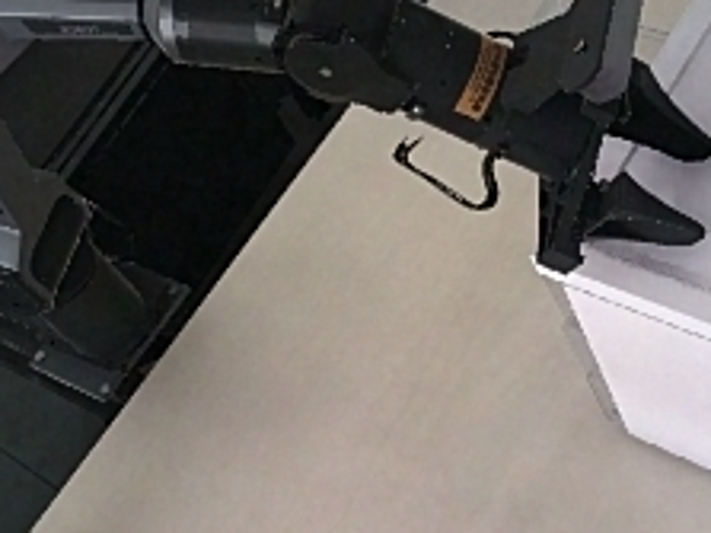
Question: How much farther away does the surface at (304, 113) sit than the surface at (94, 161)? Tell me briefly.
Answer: Close to 22.8 inches.

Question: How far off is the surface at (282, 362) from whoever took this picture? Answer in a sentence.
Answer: It's about 42.4 inches away.

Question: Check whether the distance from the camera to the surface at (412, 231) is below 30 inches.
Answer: no

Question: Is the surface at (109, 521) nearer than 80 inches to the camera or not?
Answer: yes

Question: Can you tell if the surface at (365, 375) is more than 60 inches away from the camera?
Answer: no

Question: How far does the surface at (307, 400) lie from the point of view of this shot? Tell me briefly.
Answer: Close to 41.2 inches.

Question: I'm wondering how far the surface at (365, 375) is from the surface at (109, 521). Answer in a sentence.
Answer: They're about 9.6 inches apart.

